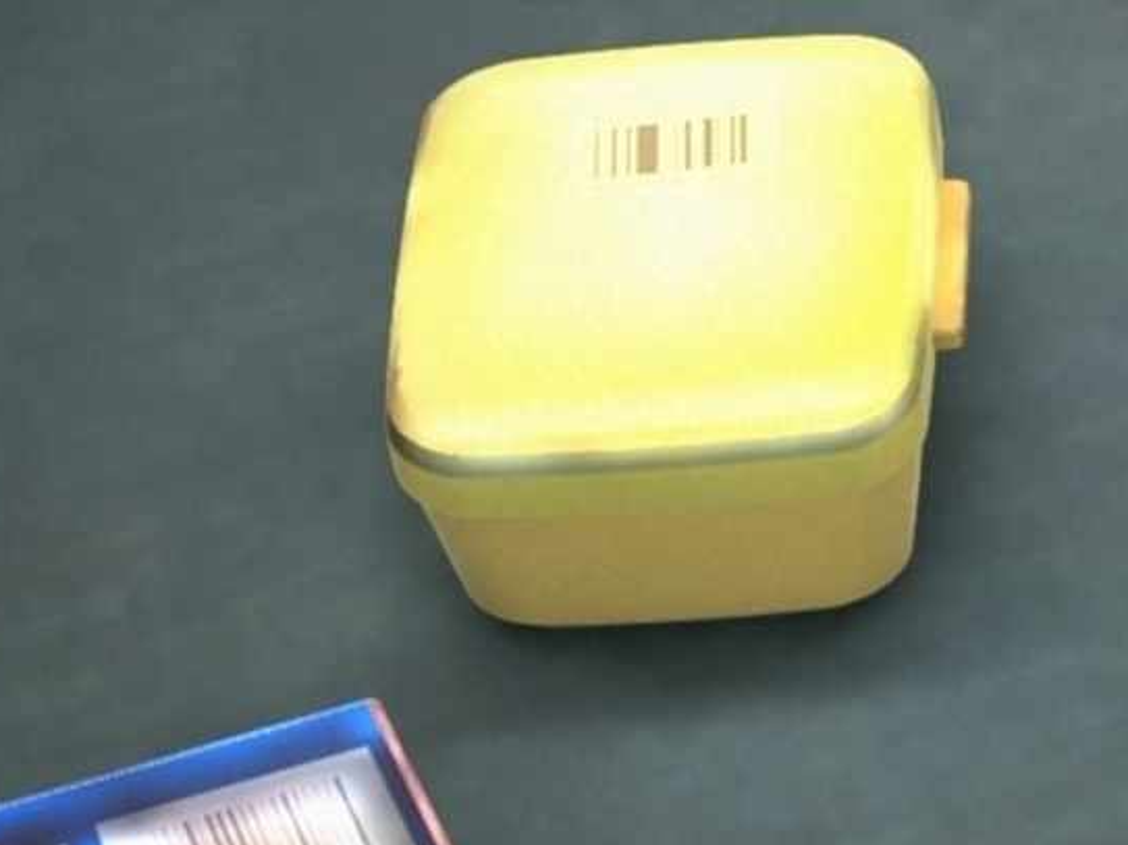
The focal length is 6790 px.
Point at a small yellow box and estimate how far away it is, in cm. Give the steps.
Pixel: (667, 295)
Opposite edges: (390, 346), (965, 317)
Apparent span = √((965 − 390)² + (346 − 317)²) = 576 px
Real span ≈ 8.2 cm
Distance from the camera = focal length × real span / apparent span = 6790 × 8.2 / 576 = 96.7 cm
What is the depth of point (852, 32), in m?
1.086
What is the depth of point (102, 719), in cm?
98.1
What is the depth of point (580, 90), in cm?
100.6
